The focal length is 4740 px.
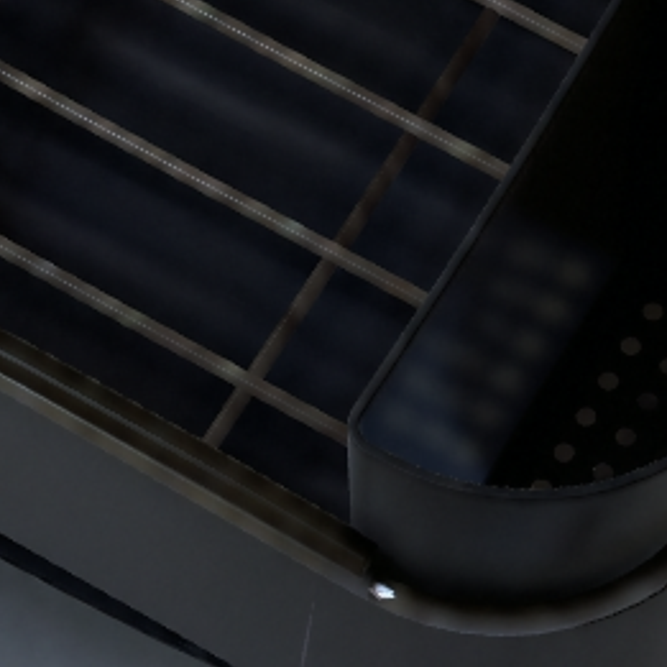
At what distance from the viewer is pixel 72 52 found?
887mm

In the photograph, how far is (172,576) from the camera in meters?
0.787

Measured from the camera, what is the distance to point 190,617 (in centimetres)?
79.7

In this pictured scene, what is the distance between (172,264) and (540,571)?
154mm

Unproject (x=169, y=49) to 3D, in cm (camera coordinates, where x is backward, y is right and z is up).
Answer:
(-88.8, -3.1, 5.3)

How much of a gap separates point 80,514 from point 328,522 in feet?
0.201

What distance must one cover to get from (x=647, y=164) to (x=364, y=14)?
96 mm

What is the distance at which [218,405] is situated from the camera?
858 mm

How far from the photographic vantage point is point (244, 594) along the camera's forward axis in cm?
77.7

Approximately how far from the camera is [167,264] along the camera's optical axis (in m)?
0.869

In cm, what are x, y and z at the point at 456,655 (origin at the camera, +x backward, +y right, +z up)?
(-75.5, 2.0, -5.1)

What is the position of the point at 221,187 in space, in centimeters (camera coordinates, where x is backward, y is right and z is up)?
(-84.8, -2.0, 2.6)

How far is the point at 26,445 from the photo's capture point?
2.544ft

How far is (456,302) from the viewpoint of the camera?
0.738 metres

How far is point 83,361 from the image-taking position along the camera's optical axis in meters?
0.860
